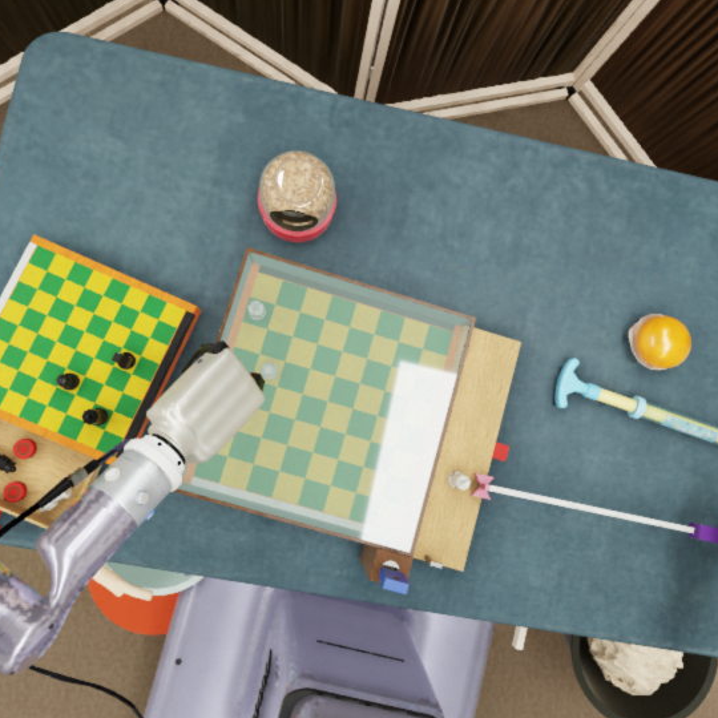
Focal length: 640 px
Prompt: Estimate the distance from the camera to the orange ball seen at (657, 337). Report lengths in cm. A rough figure will do.
Response: approx. 90 cm

Prompt: Find the real distance, not the image one, between the jar seen at (309, 185) and the orange ball seen at (657, 337). Report lengths in cm. A rough figure will do.
Response: approx. 53 cm

Prompt: depth check: the jar seen at (309, 185) vs the spot at (467, 176), which is farther
Response: the spot at (467, 176)

Prompt: Between the spot at (305, 79) and the spot at (501, 255), which is at greater depth?
Response: the spot at (305, 79)

Prompt: I want to know how far the spot at (501, 255) is from the water gun seen at (712, 435). Report lengths in cm. A rough figure will do.
Response: approx. 40 cm

Prompt: does the camera sit more than 60 cm from the spot at (688, 496)
Reply YES or NO.
Response: YES

Prompt: Is it more than 59 cm from the camera to the water gun seen at (712, 435)? Reply YES or NO.
Response: YES

Prompt: Estimate the camera's range to the spot at (549, 462). Report lengths in cm. A rough figure will do.
Response: approx. 93 cm

